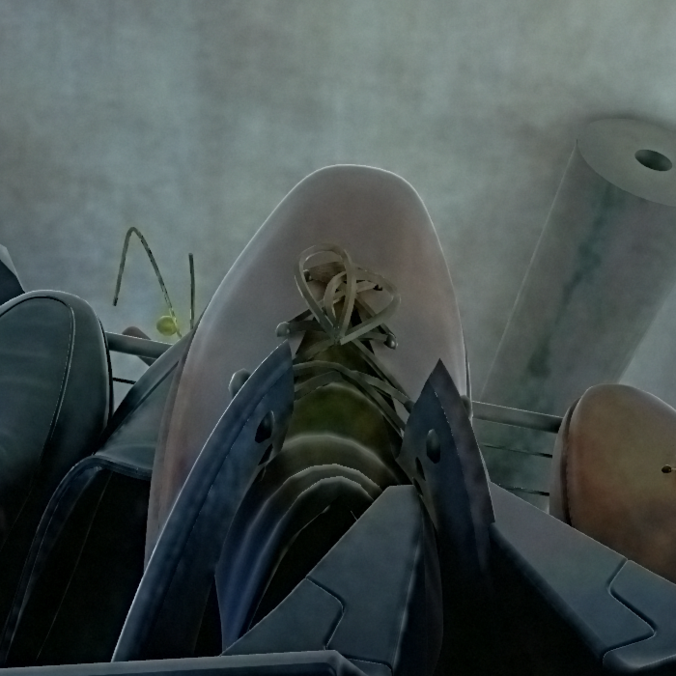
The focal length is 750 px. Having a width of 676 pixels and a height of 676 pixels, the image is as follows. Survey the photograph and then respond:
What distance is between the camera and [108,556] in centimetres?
34.5

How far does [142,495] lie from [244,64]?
37.8cm

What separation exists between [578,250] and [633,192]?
6.5cm

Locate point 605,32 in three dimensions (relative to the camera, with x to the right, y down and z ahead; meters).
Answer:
(0.200, -0.228, 0.547)

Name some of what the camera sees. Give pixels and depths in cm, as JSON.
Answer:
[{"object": "rolled mat", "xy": [635, 243], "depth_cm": 52.6}]

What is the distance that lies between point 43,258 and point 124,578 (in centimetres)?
52.4

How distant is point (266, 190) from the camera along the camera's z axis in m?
0.687

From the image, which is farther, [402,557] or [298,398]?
[298,398]

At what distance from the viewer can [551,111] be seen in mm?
597

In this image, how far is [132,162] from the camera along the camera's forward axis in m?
0.684

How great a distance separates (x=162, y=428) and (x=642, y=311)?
447 mm

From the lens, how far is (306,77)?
60.4 cm

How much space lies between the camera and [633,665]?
5.2 cm

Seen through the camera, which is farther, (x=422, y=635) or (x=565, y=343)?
(x=565, y=343)

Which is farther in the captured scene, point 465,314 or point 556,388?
point 465,314

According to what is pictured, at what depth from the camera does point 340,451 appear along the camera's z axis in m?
0.149

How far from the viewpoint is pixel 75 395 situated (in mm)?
382

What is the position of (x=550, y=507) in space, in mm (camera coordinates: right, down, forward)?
(121, 96, 418)
